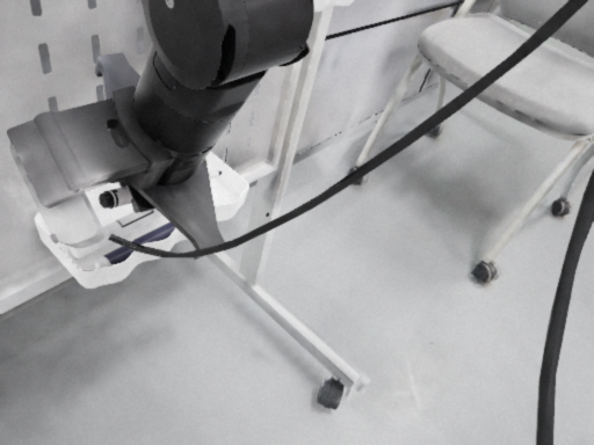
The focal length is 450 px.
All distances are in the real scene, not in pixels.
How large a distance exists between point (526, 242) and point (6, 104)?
52.22 inches

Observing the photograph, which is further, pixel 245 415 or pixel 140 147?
pixel 245 415

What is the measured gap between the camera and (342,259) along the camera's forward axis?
109.3 cm

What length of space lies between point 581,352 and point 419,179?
0.64 meters

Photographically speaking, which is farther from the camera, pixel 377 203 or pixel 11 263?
pixel 377 203

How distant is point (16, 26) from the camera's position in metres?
0.30

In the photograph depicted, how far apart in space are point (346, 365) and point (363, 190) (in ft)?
2.12

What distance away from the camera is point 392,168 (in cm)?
143.1

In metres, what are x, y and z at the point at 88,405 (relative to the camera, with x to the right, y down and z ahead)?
(-0.338, 0.297, 0.727)

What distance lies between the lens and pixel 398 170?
1.43m

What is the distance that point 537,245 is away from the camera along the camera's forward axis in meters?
1.31

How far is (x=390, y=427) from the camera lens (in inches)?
32.06

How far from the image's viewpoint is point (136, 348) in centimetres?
81.4

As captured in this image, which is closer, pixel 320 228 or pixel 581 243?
pixel 581 243

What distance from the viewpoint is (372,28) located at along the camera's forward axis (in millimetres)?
1211

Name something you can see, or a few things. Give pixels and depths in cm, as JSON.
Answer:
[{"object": "grey chair", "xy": [566, 88], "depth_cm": 96.0}]

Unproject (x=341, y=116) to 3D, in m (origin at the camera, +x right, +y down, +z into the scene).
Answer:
(0.138, -0.329, 1.387)

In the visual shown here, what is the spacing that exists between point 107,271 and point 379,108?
1372 mm
